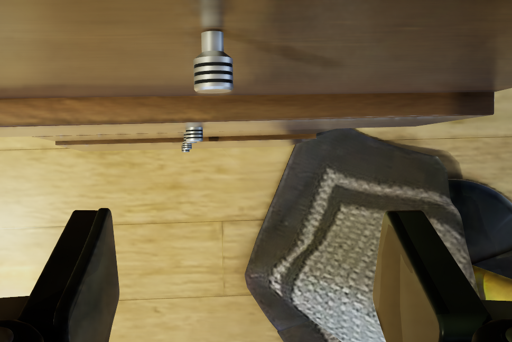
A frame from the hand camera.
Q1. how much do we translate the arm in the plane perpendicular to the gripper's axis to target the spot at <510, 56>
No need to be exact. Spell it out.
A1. Right ten centimetres, up one centimetre

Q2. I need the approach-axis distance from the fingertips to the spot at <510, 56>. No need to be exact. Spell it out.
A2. Twelve centimetres

